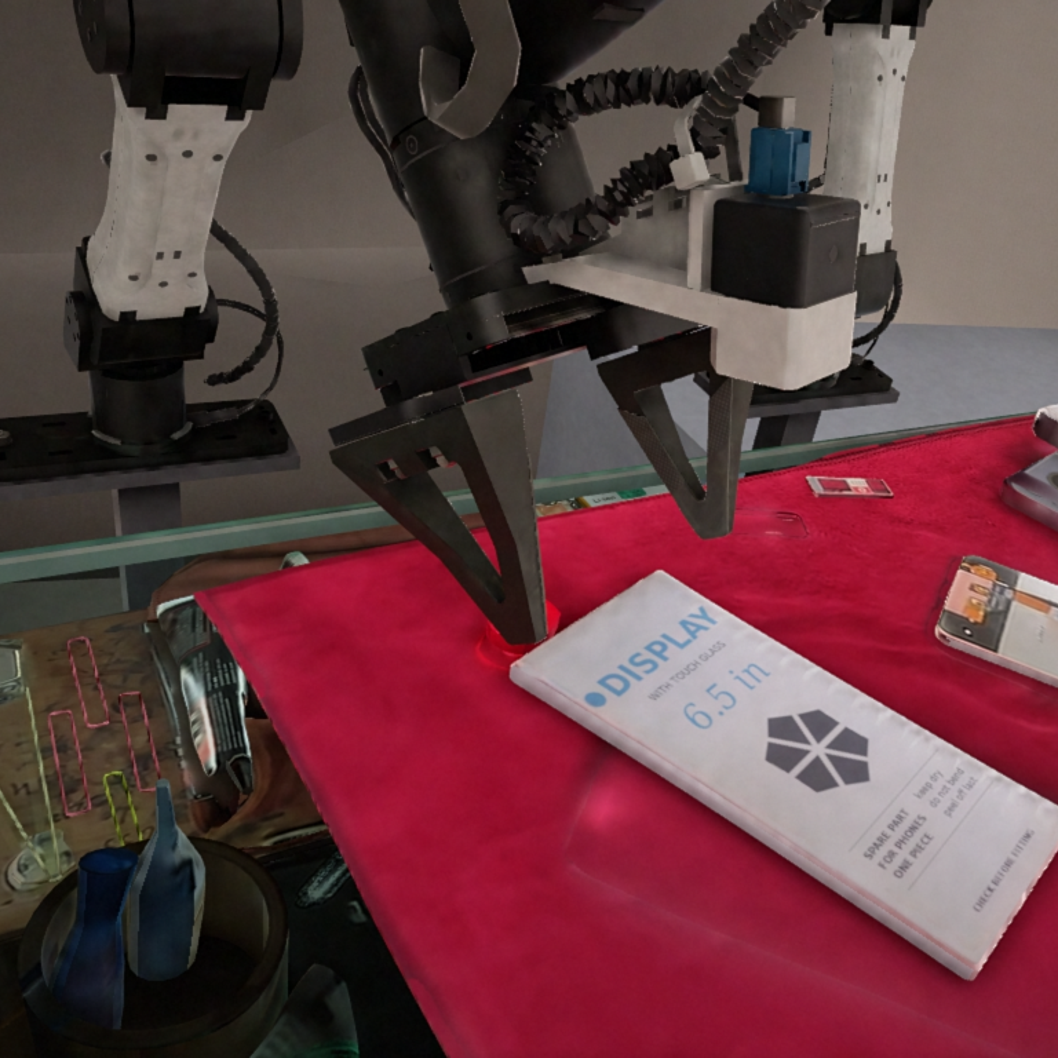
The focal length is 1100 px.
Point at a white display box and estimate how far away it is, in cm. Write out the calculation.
Pixel: (633, 660)
Edges: (586, 614), (1024, 900)
Size in pixels = √((1024 - 586)² + (900 - 614)²) = 523 px
Physical size ≈ 17.5 cm
Depth = focal length · physical size / size in pixels = 1100 · 17.5 / 523 = 36.8 cm
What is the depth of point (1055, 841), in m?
0.357
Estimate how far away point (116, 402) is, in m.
0.764
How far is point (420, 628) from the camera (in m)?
0.393
